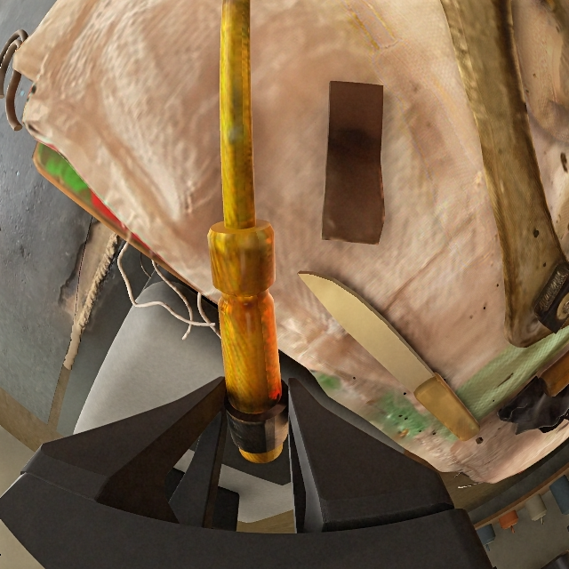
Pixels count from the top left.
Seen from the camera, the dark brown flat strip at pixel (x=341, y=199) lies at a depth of 10.3 centimetres.
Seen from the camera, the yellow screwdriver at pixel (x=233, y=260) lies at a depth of 6.8 centimetres.
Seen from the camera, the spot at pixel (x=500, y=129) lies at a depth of 8.3 centimetres.
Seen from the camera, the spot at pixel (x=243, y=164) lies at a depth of 6.3 centimetres.
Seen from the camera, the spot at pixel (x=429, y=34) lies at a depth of 7.4 centimetres.
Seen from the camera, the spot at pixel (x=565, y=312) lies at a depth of 10.7 centimetres.
